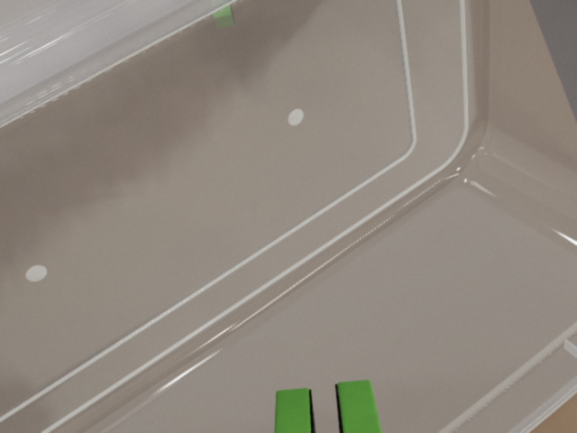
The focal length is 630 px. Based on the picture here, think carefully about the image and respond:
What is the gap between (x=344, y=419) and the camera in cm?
14.1

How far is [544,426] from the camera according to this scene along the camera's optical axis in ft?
0.783

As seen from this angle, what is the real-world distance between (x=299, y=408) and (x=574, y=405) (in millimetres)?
145

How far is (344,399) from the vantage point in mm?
148

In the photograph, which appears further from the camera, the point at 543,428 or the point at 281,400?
the point at 543,428

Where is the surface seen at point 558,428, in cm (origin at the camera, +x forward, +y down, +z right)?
(23.8, 8.0, 10.2)

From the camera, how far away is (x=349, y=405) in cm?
14.6

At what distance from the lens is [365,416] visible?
141 millimetres

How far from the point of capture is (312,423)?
0.468 ft

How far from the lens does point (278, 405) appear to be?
15.0 cm

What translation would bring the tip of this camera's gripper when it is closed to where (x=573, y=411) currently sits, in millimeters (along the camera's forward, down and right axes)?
(82, 22, 99)

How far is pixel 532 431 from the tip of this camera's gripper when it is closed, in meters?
0.118

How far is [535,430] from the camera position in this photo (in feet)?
0.781

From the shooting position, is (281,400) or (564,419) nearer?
(281,400)

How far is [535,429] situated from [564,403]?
0.052 feet

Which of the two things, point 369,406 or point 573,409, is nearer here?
point 369,406

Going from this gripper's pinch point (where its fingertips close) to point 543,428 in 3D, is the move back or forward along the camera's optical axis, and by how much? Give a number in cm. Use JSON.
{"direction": "forward", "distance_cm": 8.0}

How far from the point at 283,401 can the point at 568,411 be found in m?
0.143

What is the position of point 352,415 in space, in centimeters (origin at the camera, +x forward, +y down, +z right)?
(14.2, 4.5, 1.4)

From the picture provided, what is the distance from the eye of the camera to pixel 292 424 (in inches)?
5.61

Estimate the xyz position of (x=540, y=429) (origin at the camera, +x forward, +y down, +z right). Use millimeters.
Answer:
(238, 81, 95)

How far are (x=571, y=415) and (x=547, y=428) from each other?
0.011m
